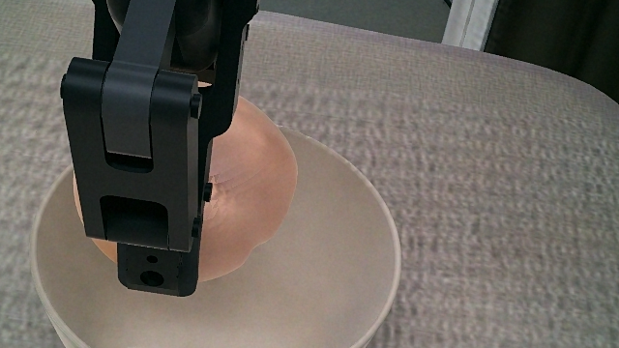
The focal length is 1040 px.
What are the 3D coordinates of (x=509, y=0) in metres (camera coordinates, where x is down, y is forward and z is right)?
(-0.130, 0.779, 0.150)

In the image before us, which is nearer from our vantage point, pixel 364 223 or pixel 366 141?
pixel 364 223

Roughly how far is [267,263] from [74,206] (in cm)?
7.6

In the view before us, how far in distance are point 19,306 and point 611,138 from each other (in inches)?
10.98

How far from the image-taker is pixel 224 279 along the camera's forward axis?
380 millimetres

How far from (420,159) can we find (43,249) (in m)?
0.19

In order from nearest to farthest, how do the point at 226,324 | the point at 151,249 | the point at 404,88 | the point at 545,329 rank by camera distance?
the point at 151,249 < the point at 226,324 < the point at 545,329 < the point at 404,88

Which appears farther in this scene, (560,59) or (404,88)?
(560,59)

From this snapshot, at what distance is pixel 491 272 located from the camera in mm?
414

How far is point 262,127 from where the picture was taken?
294 mm

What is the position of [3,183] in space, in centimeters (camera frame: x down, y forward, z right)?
(0.4, 41.8, -12.3)

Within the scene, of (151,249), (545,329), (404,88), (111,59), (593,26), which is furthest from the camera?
(593,26)

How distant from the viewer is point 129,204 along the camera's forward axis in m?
0.24

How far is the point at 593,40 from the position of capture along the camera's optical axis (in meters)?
0.74

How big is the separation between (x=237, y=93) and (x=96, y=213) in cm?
4.6

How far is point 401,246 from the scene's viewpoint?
1.366 ft

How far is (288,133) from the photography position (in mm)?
366

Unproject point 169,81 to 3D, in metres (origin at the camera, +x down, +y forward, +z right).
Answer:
(-0.018, 0.198, -0.027)

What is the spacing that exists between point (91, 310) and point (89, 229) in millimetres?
122

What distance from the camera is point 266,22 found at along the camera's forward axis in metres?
0.51

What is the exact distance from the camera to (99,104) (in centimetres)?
19.8

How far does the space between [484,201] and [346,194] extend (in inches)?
4.05

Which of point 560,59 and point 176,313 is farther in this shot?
point 560,59
